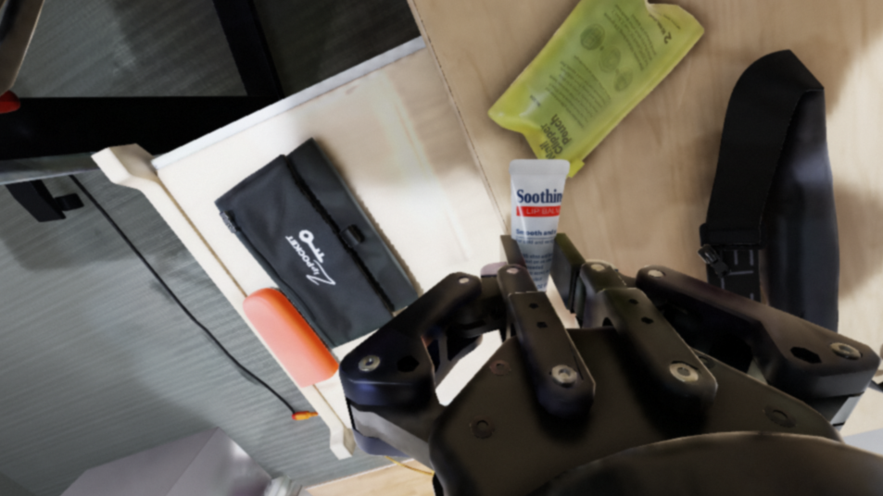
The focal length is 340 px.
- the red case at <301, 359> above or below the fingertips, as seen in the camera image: below
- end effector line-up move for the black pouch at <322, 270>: left 15.9 centimeters, then down 6.8 centimeters
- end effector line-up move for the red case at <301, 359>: left 19.8 centimeters, then down 16.9 centimeters
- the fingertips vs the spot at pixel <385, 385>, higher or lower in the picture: higher
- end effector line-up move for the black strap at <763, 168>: right 12.0 centimeters, then up 3.8 centimeters
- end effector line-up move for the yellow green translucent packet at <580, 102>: right 2.5 centimeters, then up 7.0 centimeters
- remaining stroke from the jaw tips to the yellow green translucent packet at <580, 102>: 3.2 centimeters
